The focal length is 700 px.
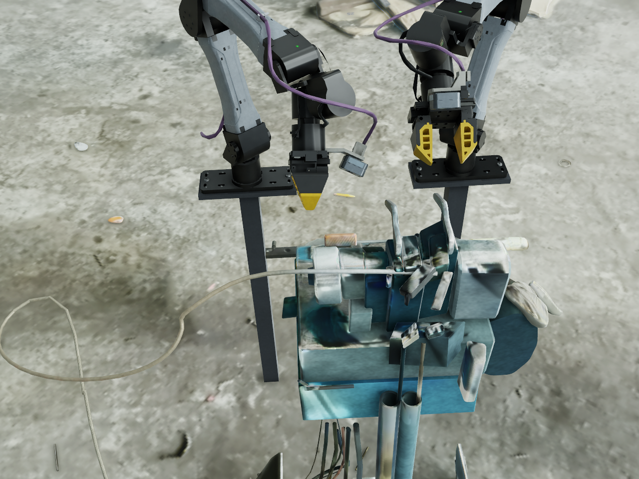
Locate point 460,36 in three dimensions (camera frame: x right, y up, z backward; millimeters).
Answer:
(233, 335, -1148)

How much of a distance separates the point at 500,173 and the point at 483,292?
1.937ft

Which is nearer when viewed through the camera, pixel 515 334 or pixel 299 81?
pixel 515 334

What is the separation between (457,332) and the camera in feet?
3.13

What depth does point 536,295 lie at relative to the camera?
1073 mm

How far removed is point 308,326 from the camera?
1.00m

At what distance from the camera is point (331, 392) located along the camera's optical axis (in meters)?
1.05

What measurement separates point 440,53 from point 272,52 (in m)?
0.27

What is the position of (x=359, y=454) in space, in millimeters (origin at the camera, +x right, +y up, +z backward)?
(66, -358, -1157)

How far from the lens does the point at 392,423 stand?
1.05 m

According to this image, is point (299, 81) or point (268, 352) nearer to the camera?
point (299, 81)

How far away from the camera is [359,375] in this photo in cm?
103.2

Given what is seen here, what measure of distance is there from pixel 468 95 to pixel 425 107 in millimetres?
87

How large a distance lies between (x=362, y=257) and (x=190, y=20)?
0.61 m

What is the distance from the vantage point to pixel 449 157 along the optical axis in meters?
1.48

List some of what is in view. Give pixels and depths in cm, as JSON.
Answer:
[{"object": "blue machine", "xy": [406, 346], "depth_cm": 93.0}, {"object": "cable", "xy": [359, 474], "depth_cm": 120.5}, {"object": "thin beige cord", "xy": [77, 351], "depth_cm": 118.7}]

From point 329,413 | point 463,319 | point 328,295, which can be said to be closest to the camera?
point 328,295

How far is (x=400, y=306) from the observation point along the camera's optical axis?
955mm
